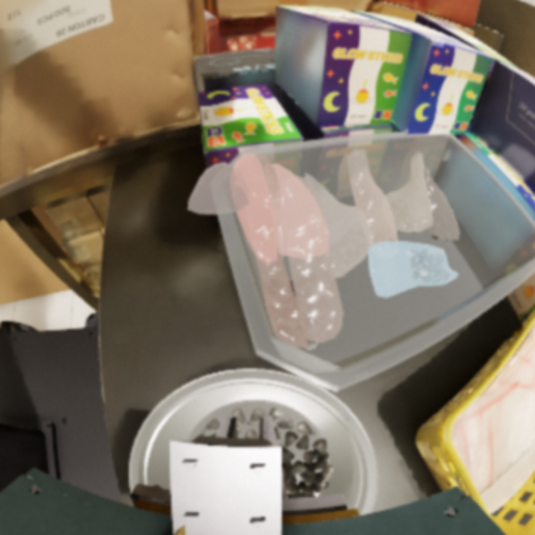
To face point (299, 96) head-on, the hand should translate four centimetres to the right and twenty-five centimetres up.
To face point (231, 70) head-on, the hand should translate three centimetres to the left and thirty-one centimetres up.
To face point (284, 18) head-on, the hand should translate three centimetres to the right and thirty-three centimetres up.
